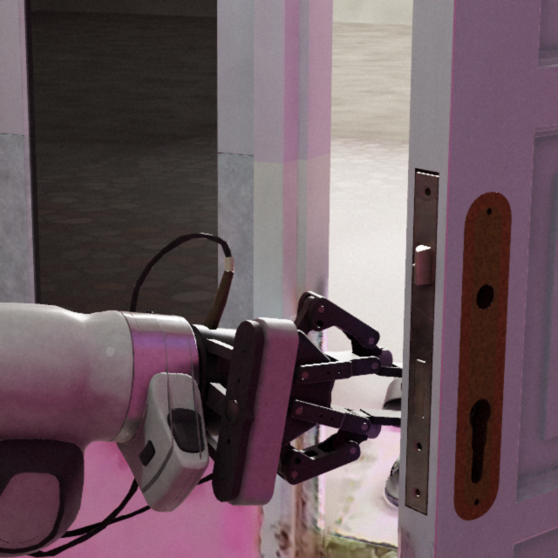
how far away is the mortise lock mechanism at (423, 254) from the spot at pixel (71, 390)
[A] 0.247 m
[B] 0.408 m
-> [A]
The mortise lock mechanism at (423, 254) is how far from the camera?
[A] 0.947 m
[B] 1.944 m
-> [A]
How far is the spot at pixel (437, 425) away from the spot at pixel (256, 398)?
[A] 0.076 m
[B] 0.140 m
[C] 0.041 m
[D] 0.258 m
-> [B]
